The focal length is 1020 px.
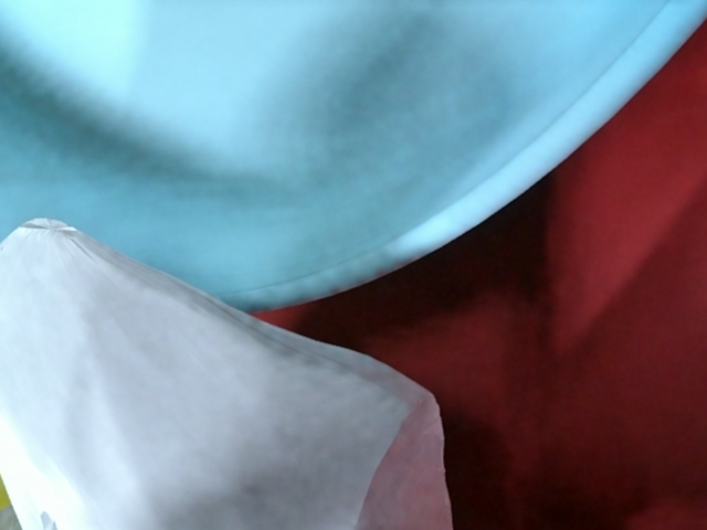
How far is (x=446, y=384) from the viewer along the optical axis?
113 millimetres

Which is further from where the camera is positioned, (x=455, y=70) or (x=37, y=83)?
(x=37, y=83)

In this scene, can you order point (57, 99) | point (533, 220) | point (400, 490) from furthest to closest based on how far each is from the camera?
point (57, 99)
point (533, 220)
point (400, 490)

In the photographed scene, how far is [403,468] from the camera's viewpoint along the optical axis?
76 millimetres

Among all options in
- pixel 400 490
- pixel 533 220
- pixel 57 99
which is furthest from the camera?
pixel 57 99

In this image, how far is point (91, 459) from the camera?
91 millimetres

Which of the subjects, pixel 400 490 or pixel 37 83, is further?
pixel 37 83

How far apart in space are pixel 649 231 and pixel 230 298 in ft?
0.126

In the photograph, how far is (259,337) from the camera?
0.255 feet

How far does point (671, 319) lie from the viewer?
0.090 meters

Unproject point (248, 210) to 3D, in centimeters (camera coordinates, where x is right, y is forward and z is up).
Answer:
(-1.2, 11.3, 0.6)

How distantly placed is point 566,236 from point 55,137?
74 mm

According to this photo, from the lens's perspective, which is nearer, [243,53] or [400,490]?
[400,490]

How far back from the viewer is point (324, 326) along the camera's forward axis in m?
0.126

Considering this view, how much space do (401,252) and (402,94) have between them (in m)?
0.026

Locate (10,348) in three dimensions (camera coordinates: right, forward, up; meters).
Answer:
(-0.033, 0.097, -0.008)

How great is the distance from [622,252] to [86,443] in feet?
0.167

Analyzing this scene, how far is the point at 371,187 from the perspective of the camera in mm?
99

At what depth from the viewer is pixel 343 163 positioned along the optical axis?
10.6cm

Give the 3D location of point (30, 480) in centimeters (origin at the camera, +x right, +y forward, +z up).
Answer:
(-3.3, 10.5, -2.2)

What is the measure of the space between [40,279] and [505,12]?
0.157 ft

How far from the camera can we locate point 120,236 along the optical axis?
12.0 cm
